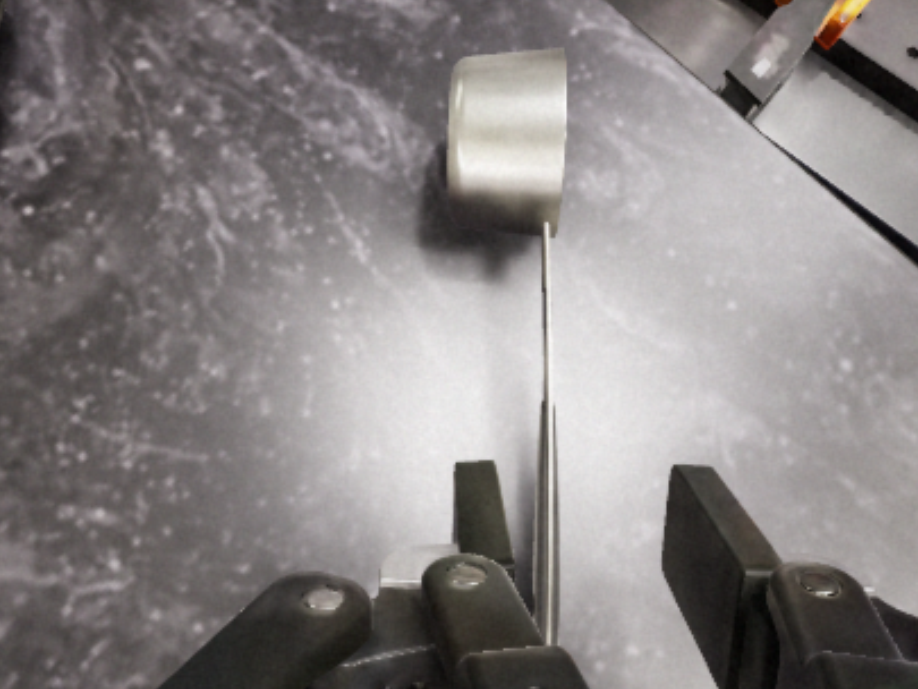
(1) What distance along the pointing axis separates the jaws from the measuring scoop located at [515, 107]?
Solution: About 5.1 cm
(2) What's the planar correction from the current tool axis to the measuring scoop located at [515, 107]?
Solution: Left 0.8 cm, then up 6.8 cm
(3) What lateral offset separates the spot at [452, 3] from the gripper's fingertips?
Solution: Left 1.9 cm
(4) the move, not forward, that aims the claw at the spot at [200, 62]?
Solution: Left 8.7 cm, then up 7.8 cm
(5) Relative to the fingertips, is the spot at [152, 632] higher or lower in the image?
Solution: Lower
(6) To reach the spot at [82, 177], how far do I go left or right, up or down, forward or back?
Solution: Left 11.4 cm, then up 4.9 cm, then forward 8.5 cm
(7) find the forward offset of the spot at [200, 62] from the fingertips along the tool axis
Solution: About 10.6 cm
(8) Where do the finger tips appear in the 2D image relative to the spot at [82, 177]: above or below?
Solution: Below
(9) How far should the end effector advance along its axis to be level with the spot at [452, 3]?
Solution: About 12.0 cm
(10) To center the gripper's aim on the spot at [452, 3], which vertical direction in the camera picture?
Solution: Up
